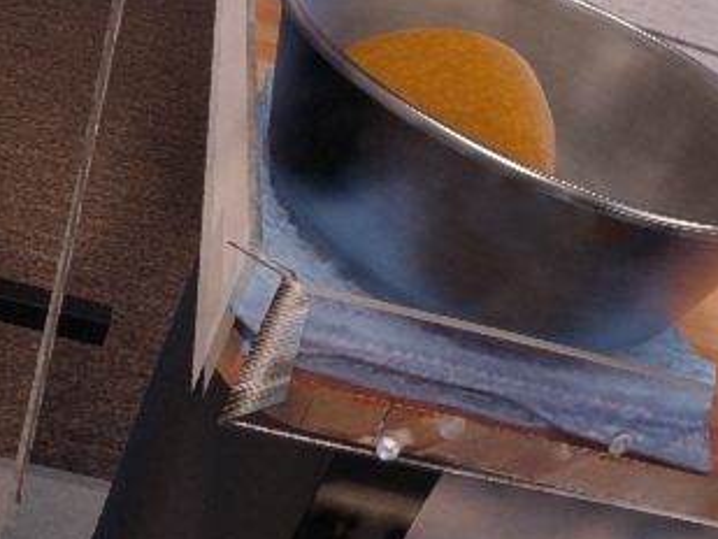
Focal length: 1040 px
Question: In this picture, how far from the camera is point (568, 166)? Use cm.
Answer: 27.2 cm

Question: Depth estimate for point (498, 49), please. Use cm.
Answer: 24.0 cm

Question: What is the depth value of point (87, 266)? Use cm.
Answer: 104.5 cm

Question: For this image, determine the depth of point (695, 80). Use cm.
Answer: 25.5 cm

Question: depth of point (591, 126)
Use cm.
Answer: 26.9 cm

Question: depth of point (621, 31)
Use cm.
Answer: 26.4 cm

